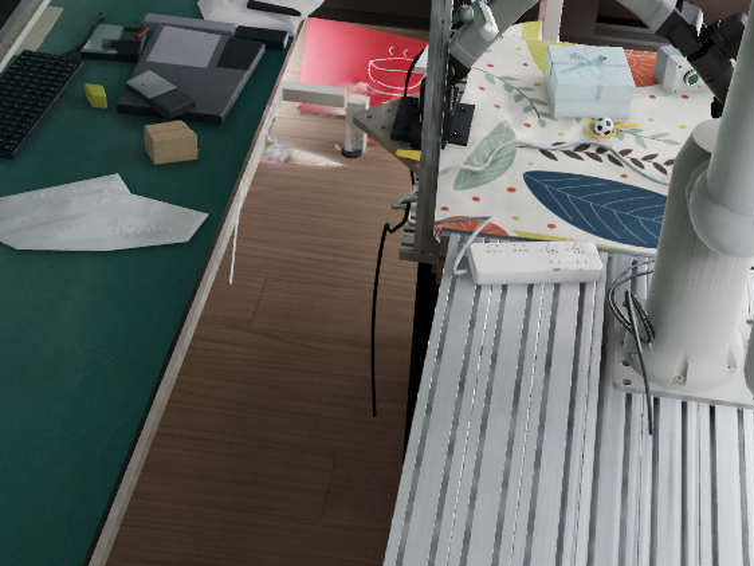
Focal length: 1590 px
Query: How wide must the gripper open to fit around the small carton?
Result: About 9 centimetres.
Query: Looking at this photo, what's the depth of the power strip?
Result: The depth is 246 centimetres.
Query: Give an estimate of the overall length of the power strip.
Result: 21 centimetres.
